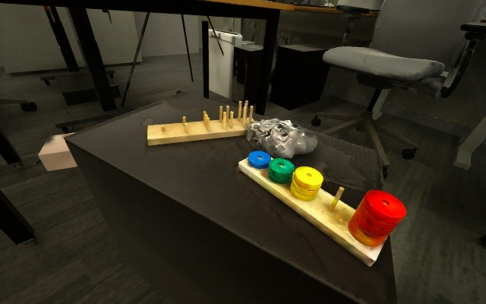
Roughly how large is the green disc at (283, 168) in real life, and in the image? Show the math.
Physical size ≈ 3.6 cm
Endpoints: (268, 168), (294, 168)
Size in pixels = 294 - 268 = 26 px
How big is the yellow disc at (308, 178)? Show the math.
Physical size ≈ 3.5 cm
Endpoints: (293, 173), (321, 182)
Size in pixels = √((321 - 293)² + (182 - 173)²) = 29 px
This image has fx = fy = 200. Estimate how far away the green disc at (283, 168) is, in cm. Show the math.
Distance = focal length × physical size / size in pixels = 200 × 3.6 / 26 = 27.7 cm
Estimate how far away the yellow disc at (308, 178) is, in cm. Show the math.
Distance = focal length × physical size / size in pixels = 200 × 3.5 / 29 = 24.1 cm
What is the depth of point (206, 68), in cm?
134.1
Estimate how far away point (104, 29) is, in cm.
213.8
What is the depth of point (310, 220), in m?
0.25
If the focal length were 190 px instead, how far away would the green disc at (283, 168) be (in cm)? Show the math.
Distance = focal length × physical size / size in pixels = 190 × 3.6 / 26 = 26.3 cm
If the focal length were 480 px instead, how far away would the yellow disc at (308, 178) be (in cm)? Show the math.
Distance = focal length × physical size / size in pixels = 480 × 3.5 / 29 = 57.9 cm
